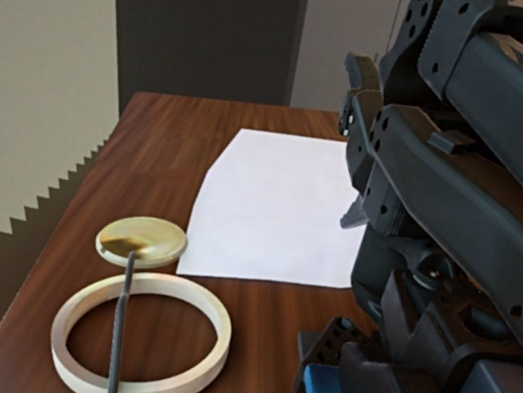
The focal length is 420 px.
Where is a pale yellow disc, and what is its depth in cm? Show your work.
Location: (164, 247)
Edges: (96, 242), (188, 242)
Size in the image = 188 − 96 = 92 px
True size ≈ 6.5 cm
Distance = focal length × true size ÷ size in the image = 420 × 6.5 ÷ 92 = 29.7 cm
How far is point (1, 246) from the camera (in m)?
1.600
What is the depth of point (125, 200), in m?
0.369
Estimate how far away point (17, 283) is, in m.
1.424
